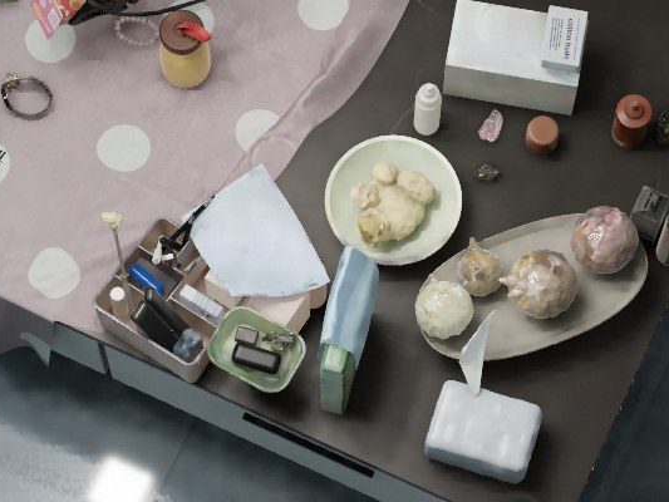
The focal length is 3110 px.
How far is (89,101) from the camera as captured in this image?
438.2 cm

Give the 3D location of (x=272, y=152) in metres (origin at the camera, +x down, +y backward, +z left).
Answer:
(-0.138, -4.358, 0.086)

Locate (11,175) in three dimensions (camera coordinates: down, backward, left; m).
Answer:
(-0.106, -4.349, 0.452)

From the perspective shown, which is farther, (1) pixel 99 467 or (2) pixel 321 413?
(1) pixel 99 467

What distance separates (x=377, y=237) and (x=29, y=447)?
0.745 metres

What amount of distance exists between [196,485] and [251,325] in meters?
0.559

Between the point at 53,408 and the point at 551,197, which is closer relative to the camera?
the point at 551,197

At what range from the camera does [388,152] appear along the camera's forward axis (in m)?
4.320

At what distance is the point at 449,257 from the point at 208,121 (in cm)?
39.3

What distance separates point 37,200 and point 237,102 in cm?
31.5

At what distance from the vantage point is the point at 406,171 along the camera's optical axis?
4270mm

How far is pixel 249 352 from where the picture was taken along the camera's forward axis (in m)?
4.142

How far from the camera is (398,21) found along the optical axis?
441.8 cm

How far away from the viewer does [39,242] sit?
4.320 m

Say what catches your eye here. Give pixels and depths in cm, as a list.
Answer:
- white box [506,73]: 427.0 cm
- reddish-brown cylinder [544,146]: 431.5 cm
- white paper sheet [264,236]: 421.4 cm
- green tea pack [333,400]: 418.3 cm
- cream-coloured lumpy food [390,216]: 427.3 cm
- pomegranate [605,241]: 416.9 cm

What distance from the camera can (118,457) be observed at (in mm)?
4673

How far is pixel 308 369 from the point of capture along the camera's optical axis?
426.6 centimetres
